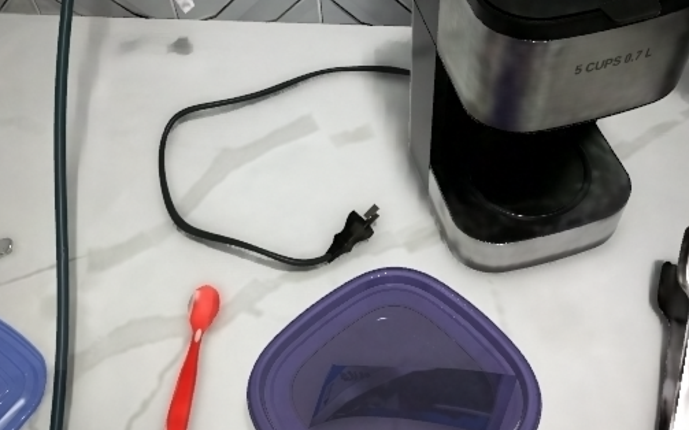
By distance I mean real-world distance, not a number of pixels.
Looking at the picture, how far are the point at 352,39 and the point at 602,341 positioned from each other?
37.7 cm

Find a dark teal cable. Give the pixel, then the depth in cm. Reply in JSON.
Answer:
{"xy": [60, 300], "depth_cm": 55.0}

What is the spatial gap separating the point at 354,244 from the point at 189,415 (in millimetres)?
184

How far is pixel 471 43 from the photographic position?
1.477 ft

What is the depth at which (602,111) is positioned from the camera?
0.479m

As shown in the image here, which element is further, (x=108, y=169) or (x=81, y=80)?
(x=81, y=80)

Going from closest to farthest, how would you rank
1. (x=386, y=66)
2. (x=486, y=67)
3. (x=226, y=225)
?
(x=486, y=67) → (x=226, y=225) → (x=386, y=66)

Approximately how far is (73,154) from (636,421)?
0.520 meters

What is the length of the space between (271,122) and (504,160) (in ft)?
0.722

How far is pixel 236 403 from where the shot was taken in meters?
0.573

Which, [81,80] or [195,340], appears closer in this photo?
[195,340]

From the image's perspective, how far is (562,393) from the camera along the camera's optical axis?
56.4cm

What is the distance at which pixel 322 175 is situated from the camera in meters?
0.687

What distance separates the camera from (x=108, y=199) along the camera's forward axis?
68.6cm

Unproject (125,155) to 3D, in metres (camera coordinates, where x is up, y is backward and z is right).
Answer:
(0.054, -0.713, -0.199)

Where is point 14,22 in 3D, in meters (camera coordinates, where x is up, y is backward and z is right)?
(0.202, -0.825, -0.346)

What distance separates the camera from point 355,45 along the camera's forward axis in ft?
2.543

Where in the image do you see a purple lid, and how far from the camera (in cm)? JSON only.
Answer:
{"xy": [330, 412], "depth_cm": 51.7}

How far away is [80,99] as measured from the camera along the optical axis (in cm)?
75.6
